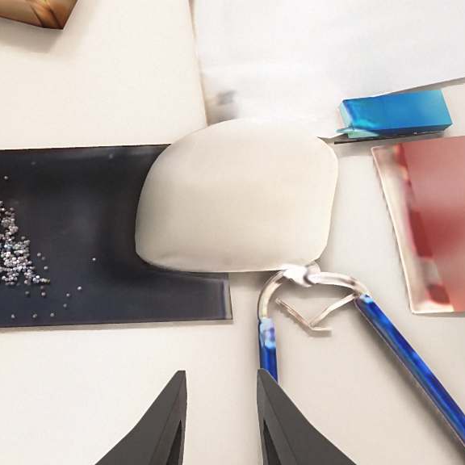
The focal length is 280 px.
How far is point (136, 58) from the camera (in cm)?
19.4
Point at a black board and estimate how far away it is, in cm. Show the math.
Pixel: (57, 200)
Edges: (59, 147), (65, 325)
Size in pixels = sqrt((65 - 59)^2 + (325 - 147)^2) = 178 px
Real size ≈ 10.7 cm
Distance = focal length * real size / size in pixels = 280 * 10.7 / 178 = 16.8 cm
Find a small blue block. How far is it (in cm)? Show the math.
Pixel: (371, 113)
Edges: (343, 121), (448, 110)
Size in pixels = sqrt((448 - 343)^2 + (121 - 110)^2) = 106 px
Real size ≈ 6.6 cm
Distance = focal length * real size / size in pixels = 280 * 6.6 / 106 = 17.4 cm
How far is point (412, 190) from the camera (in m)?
0.16
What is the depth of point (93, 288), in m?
0.15
